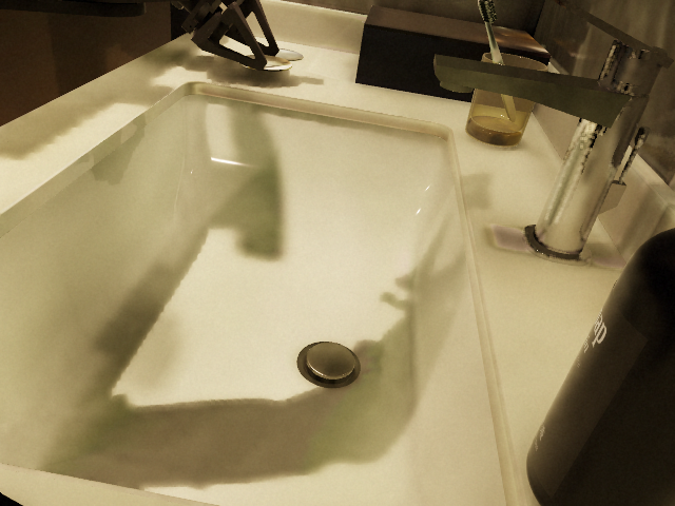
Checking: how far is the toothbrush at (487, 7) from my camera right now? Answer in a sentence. The toothbrush at (487, 7) lies at roughly 51.3 cm from the camera.
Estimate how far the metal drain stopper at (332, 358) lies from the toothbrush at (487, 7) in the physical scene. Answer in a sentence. Between the toothbrush at (487, 7) and the metal drain stopper at (332, 358), the distance is 37.2 cm.
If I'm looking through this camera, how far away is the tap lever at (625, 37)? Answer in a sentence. In camera coordinates, the tap lever at (625, 37) has a depth of 32.8 cm.
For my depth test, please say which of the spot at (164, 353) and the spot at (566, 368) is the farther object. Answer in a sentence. Measured from the camera, the farther of the spot at (164, 353) and the spot at (566, 368) is the spot at (164, 353).
